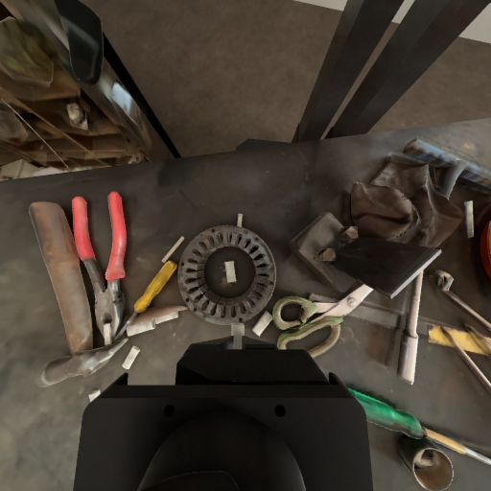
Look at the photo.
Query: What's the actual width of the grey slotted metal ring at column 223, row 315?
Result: 0.129 m
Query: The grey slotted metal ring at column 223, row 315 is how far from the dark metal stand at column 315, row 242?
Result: I get 0.160 m.
